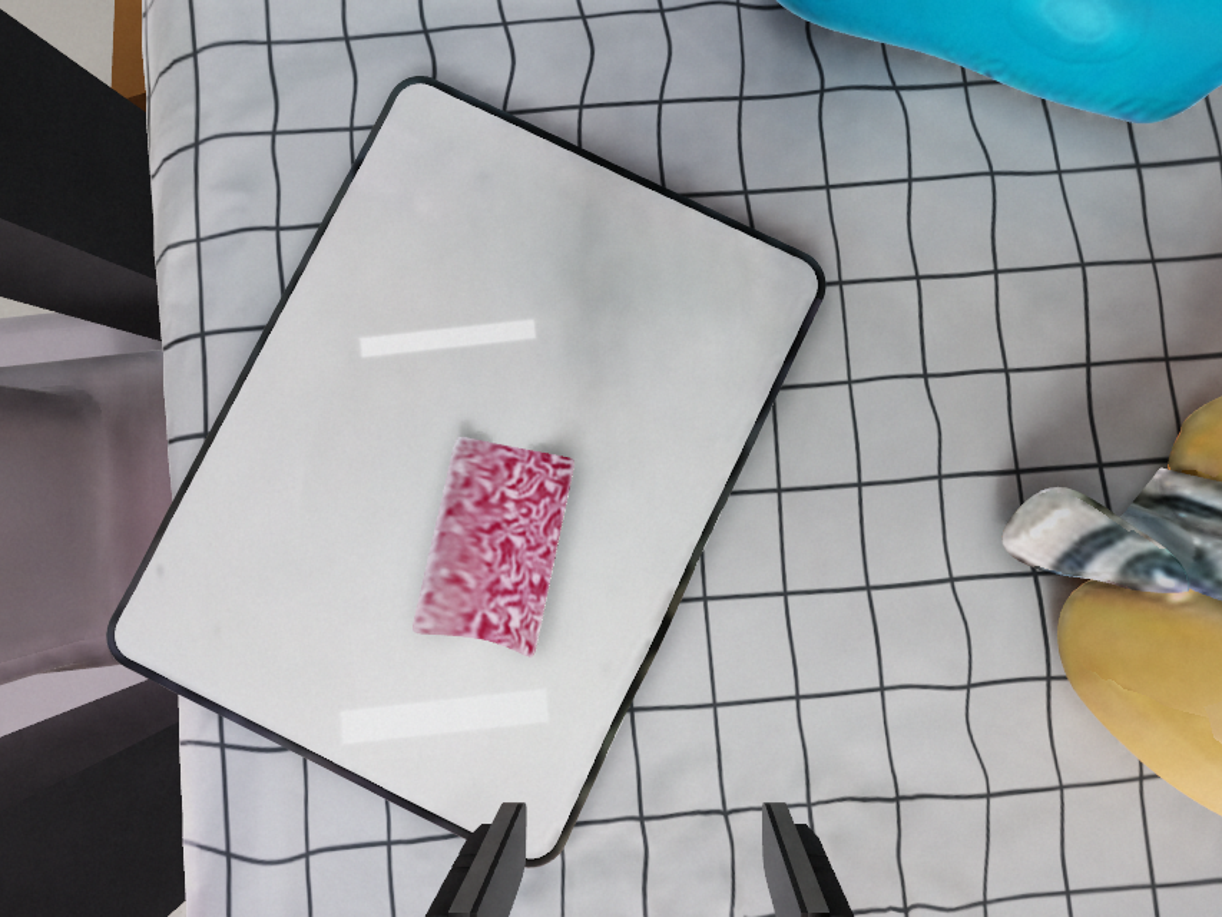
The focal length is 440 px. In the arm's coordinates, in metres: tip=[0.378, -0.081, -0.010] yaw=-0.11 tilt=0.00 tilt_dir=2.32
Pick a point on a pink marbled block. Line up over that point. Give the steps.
Pink marbled block: at (480, 553)
Where the gripper would land: (649, 719)
Error right in the image ≈ -0.075 m
Error up in the image ≈ 0.076 m
Image right, in the arm's axes = (cos(yaw), sin(yaw)) = (cos(-0.11), sin(-0.11)) = (0.994, -0.110)
Image up, in the arm's axes = (-sin(yaw), cos(yaw)) = (0.110, 0.994)
Move = error right × image right + error up × image up = -0.075 × (0.994, -0.110) + 0.076 × (0.110, 0.994) = (-0.066, 0.084) m
Goal = tip + move = (0.378, -0.081) + (-0.066, 0.084) = (0.312, 0.003) m
Distance to move = √((-0.066)² + 0.084²) = 0.107 m
Lined up to begin with (within 0.02 m)? 0.107 ≥ 0.02, so no
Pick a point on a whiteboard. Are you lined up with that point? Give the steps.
Whiteboard: at (252, 611)
Where the gripper would land: (649, 719)
Error right in the image ≈ -0.178 m
Error up in the image ≈ 0.051 m
Image right, in the arm's axes = (cos(yaw), sin(yaw)) = (cos(-0.11), sin(-0.11)) = (0.994, -0.110)
Image up, in the arm's axes = (-sin(yaw), cos(yaw)) = (0.110, 0.994)
Move = error right × image right + error up × image up = -0.178 × (0.994, -0.110) + 0.051 × (0.110, 0.994) = (-0.171, 0.070) m
Goal = tip + move = (0.378, -0.081) + (-0.171, 0.070) = (0.207, -0.011) m
Distance to move = √((-0.171)² + 0.070²) = 0.185 m
Lined up (within 0.02 m)? 0.185 ≥ 0.02, so no
